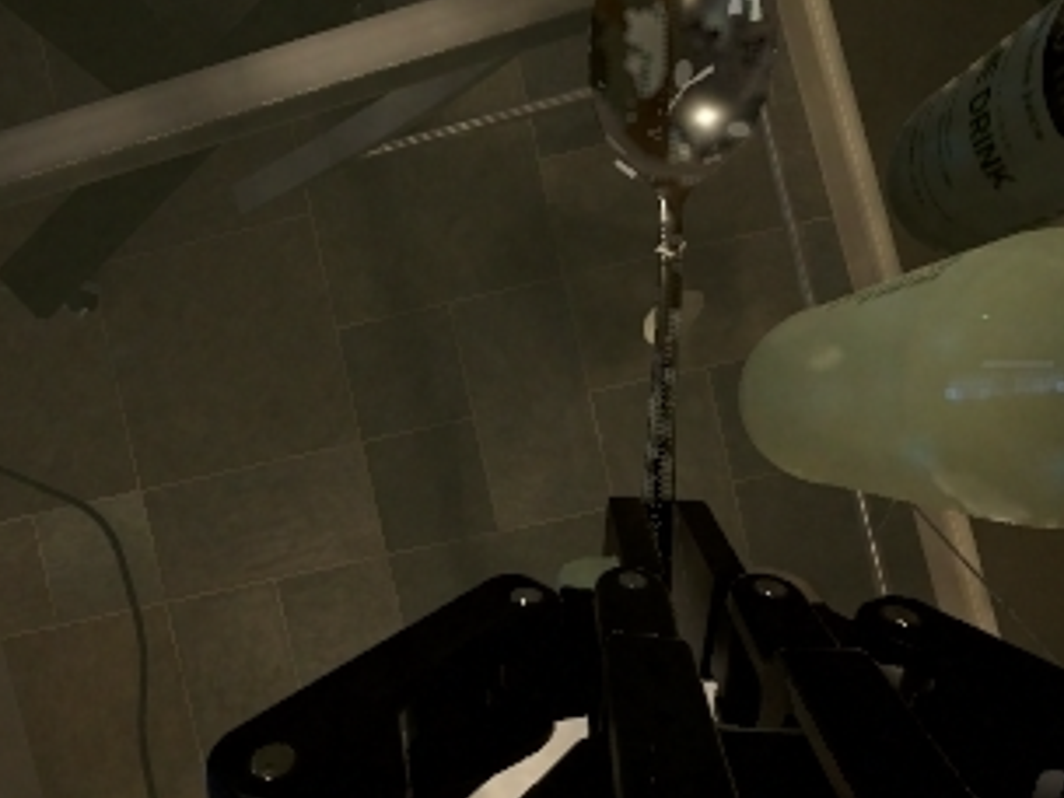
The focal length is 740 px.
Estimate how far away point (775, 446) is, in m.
0.192
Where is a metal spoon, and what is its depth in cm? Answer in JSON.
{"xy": [677, 36], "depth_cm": 17.9}
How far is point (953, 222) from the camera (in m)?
0.190
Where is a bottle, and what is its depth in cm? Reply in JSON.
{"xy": [978, 386], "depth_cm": 10.8}
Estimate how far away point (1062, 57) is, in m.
0.140
